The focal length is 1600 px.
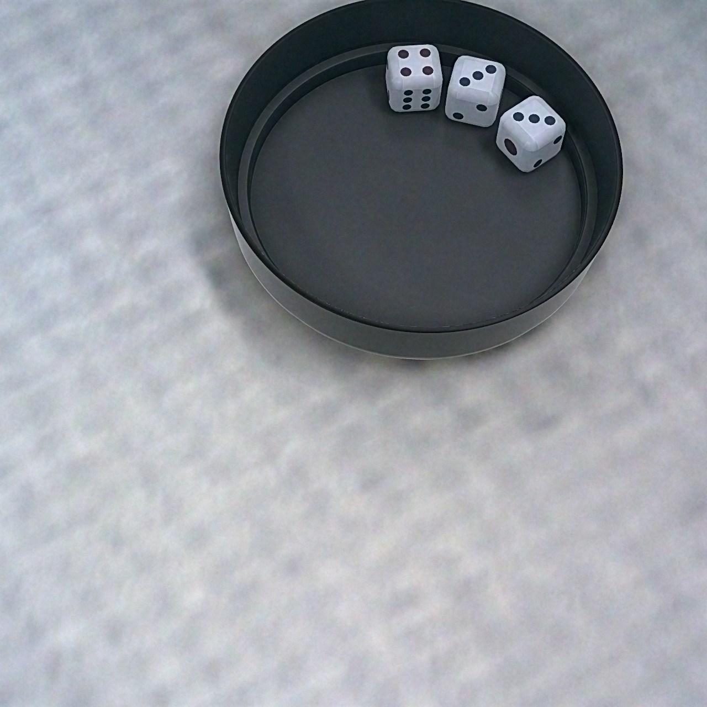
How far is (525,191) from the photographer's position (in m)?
0.341

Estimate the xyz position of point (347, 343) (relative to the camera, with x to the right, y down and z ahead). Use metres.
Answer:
(-0.001, -0.002, 0.320)

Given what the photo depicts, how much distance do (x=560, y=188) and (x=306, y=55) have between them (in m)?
0.062

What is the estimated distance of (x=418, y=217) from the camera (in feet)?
1.106

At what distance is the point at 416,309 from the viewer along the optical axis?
0.327 meters

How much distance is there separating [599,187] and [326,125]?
0.060 metres

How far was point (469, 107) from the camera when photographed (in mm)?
342

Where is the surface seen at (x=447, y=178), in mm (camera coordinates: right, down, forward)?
(20, -38, 342)

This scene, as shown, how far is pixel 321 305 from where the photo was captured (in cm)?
30.8

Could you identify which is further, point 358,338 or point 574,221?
point 574,221

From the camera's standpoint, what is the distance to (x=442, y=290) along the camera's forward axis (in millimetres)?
329

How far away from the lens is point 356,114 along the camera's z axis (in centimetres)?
34.9

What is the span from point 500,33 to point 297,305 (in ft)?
0.260

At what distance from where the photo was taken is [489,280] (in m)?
0.331

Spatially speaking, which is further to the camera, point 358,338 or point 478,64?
point 478,64

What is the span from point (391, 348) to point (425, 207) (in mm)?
38
